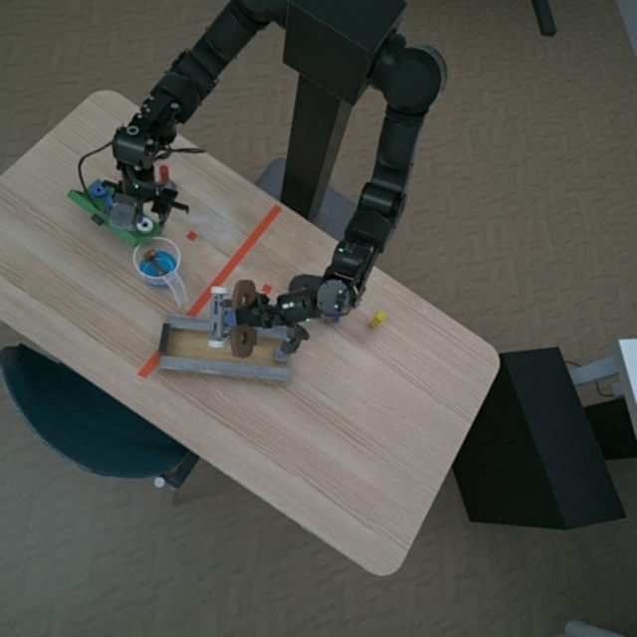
Prompt: For the clear beaker at (168, 250) and the brown slab at (241, 290), how much farther from the camera is the first? [cm] A rough figure will do.
Response: 18 centimetres

Prompt: For point (573, 458) and point (152, 230), how much farther from the camera is the first? [cm] A rough figure will do.
Response: 29 centimetres

Prompt: For point (367, 124) and point (381, 478), how much farther from the camera is the first? [cm] A rough figure will do.
Response: 122 centimetres

Prompt: For point (87, 539) and point (12, 231), how much farther from the camera is the first? [cm] A rough figure will do.
Response: 51 centimetres

Prompt: How much distance lies between the brown slab at (241, 290) and point (381, 478), point to point? [cm] A rough figure will do.
Response: 50 centimetres

Prompt: Less than 80 centimetres from the camera: is that where point (117, 608) is?
Response: No

Prompt: If you measured straight from point (117, 608) to point (573, 458) with a ruler, what would you get? [cm] A rough figure will do.
Response: 139 centimetres

